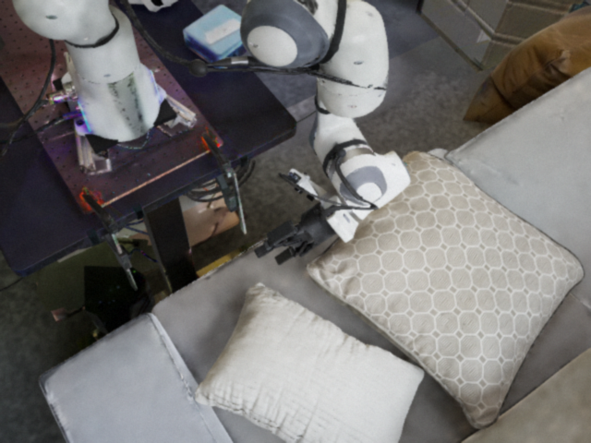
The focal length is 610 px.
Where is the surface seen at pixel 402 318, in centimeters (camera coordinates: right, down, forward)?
(22.0, 20.1, 125.0)

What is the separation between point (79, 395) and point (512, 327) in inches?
34.88

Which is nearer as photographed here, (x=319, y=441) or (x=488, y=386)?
(x=319, y=441)

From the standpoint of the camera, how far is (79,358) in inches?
48.50

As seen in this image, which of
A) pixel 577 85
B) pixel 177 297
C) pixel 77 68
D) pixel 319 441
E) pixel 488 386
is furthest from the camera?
pixel 577 85

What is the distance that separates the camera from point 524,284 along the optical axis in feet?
4.26

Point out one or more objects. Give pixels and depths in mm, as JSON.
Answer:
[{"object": "patterned beige pillow", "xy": [440, 261], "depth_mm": 1273}, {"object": "small white pillow", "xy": [292, 355], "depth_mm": 1177}, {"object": "black orange clamp", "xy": [90, 204], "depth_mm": 1083}]

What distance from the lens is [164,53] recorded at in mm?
837

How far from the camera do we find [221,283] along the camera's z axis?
141.1 centimetres

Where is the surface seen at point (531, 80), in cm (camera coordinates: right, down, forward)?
(76.8, -45.8, 197.2)

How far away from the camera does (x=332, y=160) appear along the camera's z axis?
1.13 metres

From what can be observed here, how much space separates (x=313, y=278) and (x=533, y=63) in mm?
1150

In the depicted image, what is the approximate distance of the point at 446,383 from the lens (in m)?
1.24

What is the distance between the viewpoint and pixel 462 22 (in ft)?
7.58

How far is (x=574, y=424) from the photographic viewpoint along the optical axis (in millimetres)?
1022

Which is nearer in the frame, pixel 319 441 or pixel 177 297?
pixel 319 441

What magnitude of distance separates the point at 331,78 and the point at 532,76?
4.376 ft

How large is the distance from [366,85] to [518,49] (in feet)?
4.51
